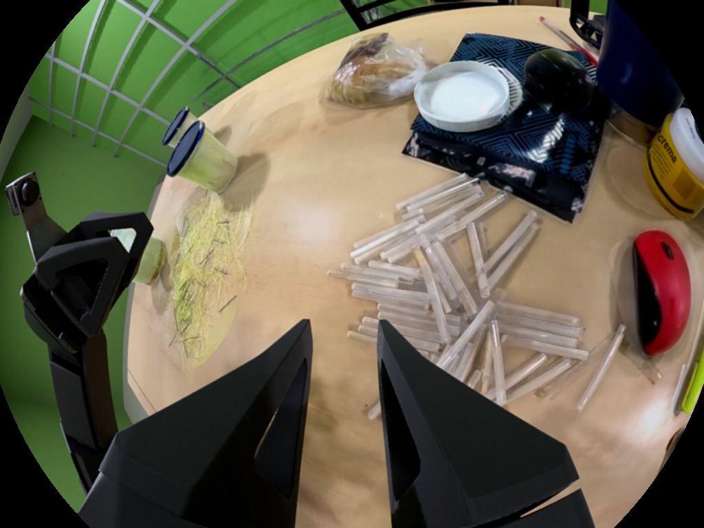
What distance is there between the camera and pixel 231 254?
13.03 inches

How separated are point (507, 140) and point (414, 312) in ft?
0.576

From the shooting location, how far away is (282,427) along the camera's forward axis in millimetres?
67

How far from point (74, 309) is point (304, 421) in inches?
6.74

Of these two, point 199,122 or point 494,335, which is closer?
point 494,335

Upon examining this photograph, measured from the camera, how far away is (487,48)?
0.206 metres

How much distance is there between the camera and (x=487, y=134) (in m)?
0.194

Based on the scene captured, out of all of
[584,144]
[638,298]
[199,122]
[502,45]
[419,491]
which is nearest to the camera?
[419,491]

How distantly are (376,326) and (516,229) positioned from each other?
13.7 centimetres

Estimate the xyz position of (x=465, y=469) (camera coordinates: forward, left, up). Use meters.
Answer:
(0.023, -0.015, -0.026)

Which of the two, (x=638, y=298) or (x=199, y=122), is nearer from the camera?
(x=638, y=298)

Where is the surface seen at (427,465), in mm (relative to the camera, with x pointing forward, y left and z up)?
(32, -12, -33)

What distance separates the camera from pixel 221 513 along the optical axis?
2.0 centimetres

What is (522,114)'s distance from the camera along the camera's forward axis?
178 millimetres

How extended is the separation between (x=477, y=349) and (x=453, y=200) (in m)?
0.121

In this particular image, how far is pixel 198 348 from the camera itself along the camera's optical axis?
1.079ft

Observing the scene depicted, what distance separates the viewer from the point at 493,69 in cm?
17.9
